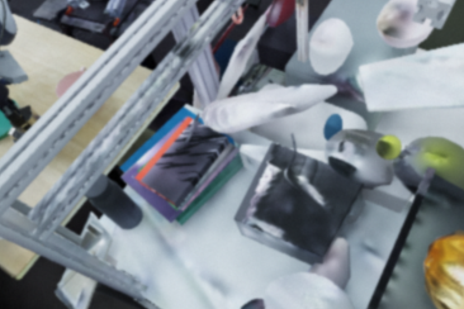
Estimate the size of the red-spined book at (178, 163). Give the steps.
True size ≈ 22.9 cm
Edge pixels: (155, 193), (209, 127)
Size in pixels = √((209 - 155)² + (193 - 127)²) = 85 px
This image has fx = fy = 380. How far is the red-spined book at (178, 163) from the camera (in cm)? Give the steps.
Distance from the camera = focal length · true size / size in pixels = 380 · 22.9 / 85 = 102.4 cm
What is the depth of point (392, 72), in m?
1.176
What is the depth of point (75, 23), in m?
1.627
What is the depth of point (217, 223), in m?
1.094
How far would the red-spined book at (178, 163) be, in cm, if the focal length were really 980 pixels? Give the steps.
Distance from the camera = focal length · true size / size in pixels = 980 · 22.9 / 85 = 264.0 cm
